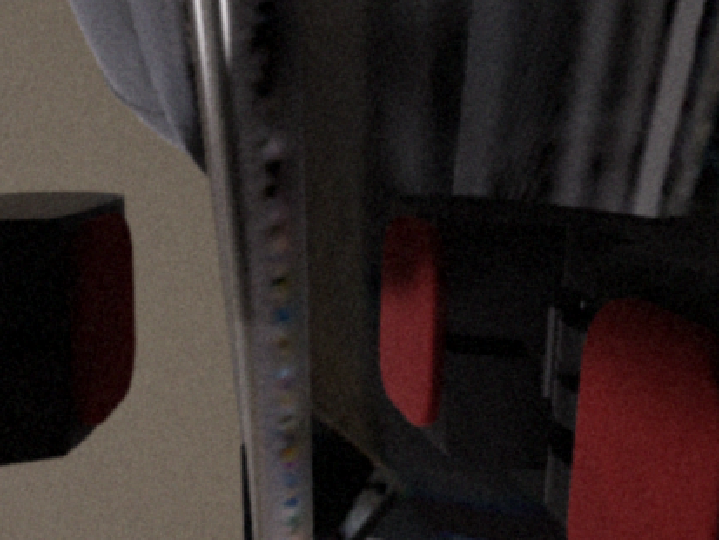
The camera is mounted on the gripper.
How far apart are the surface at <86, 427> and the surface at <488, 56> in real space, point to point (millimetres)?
Just about 110 millimetres.
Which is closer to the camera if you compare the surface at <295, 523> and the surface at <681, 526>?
The surface at <681, 526>, by the look of it.
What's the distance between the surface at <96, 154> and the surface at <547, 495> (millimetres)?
Around 625 millimetres.
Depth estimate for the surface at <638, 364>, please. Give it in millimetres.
About 80 millimetres from the camera.
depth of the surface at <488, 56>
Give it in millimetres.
That's 181 millimetres.
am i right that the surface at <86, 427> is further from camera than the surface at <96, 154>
no
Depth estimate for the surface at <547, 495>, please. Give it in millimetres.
That's 123 millimetres.
